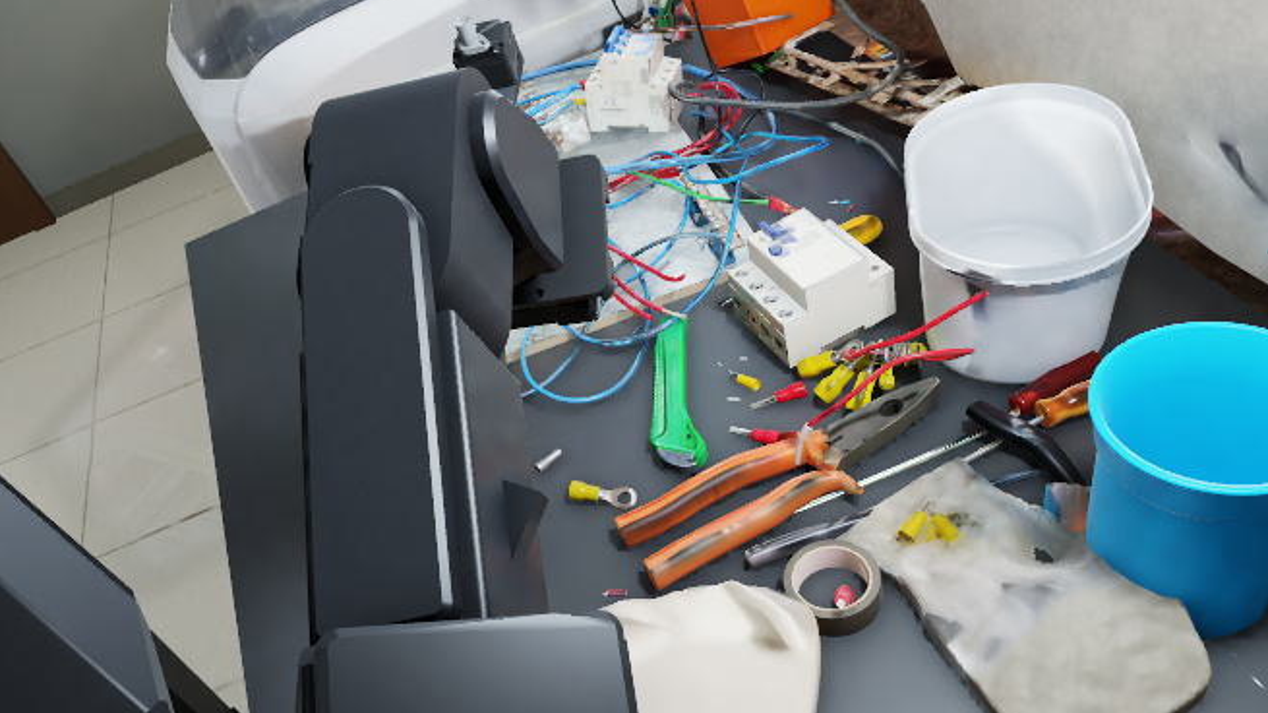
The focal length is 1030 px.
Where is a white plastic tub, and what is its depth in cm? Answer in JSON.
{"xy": [1056, 192], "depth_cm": 71.3}
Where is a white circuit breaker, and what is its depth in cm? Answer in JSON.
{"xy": [800, 303], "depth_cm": 68.2}
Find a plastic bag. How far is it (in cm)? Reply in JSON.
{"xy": [1086, 655], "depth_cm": 49.5}
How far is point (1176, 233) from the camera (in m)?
0.725
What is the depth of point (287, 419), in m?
0.832
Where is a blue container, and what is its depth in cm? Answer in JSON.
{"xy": [1207, 514], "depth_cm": 44.1}
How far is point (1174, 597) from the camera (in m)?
0.494
